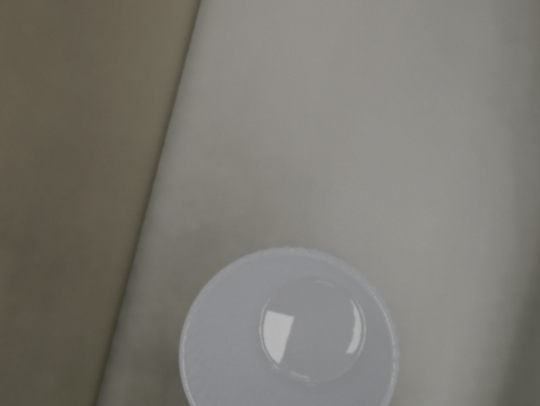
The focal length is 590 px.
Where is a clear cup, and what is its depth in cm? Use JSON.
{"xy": [249, 357], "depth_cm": 27.9}
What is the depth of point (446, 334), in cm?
30.6
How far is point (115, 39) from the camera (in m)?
0.235
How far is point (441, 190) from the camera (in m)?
0.304
